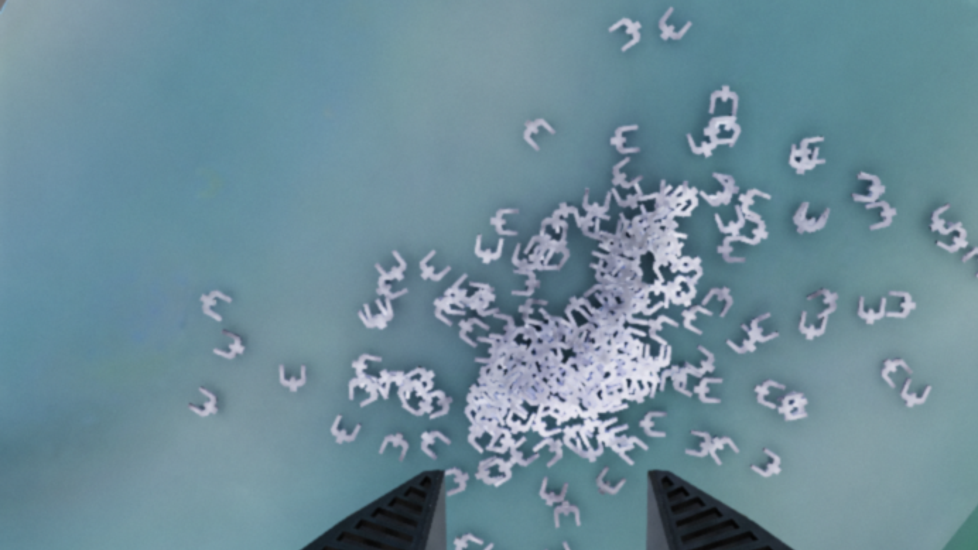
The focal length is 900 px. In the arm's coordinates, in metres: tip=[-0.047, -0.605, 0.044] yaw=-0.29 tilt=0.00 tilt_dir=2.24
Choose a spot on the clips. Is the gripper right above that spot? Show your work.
Clips: pixel (558, 245)
Spot straight below the gripper: (545, 432)
Error right in the image ≈ 0.003 m
Error up in the image ≈ 0.051 m
Image right, in the arm's axes = (cos(yaw), sin(yaw)) = (cos(-0.29), sin(-0.29)) = (0.958, -0.286)
Image up, in the arm's axes = (-sin(yaw), cos(yaw)) = (0.286, 0.958)
Move = error right × image right + error up × image up = 0.003 × (0.958, -0.286) + 0.051 × (0.286, 0.958) = (0.017, 0.048) m
Goal = tip + move = (-0.047, -0.605) + (0.017, 0.048) = (-0.030, -0.557) m
Length of the move = √(0.017² + 0.048²) = 0.051 m
Lined up (within 0.02 m)? 0.051 ≥ 0.02, so no
